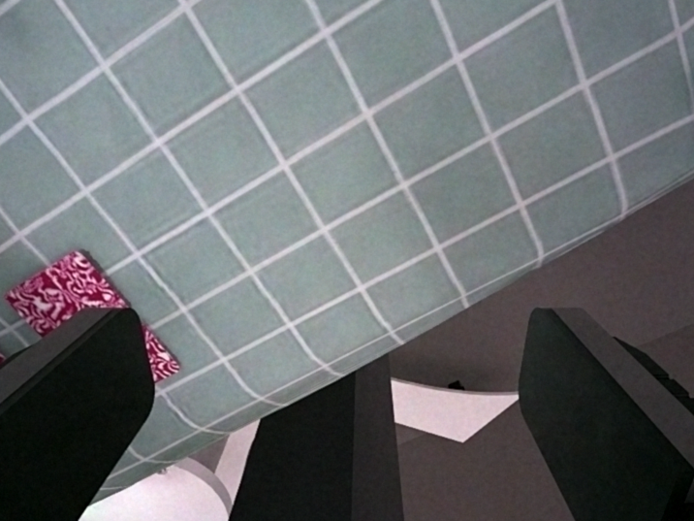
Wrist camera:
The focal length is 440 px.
left-right and up-down from the gripper axis to the spot at (541, 33) = 0.083m to the right, 0.067m up.
required lateral move for the spot at (209, 256) = Left.
the spot at (272, 201) side relative to gripper (left/right) = Left.
